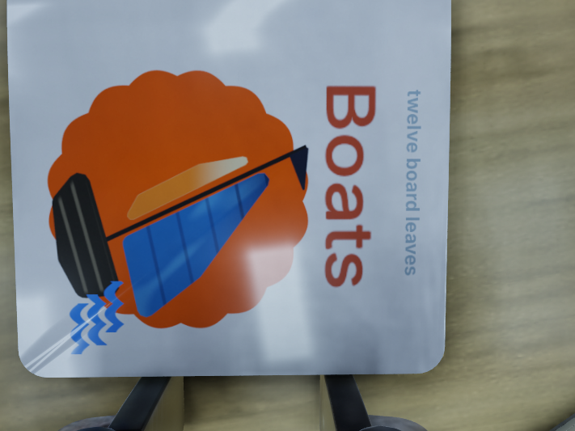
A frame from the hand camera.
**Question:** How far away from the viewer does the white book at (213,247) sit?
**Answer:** Depth: 4.0 inches.

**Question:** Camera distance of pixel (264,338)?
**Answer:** I'd say 4.0 inches.

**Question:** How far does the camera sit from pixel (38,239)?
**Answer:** That's 3.9 inches.

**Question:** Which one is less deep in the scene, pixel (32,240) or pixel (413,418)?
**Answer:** Should be pixel (32,240).

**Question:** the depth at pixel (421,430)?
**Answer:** Estimated at 3.5 inches.

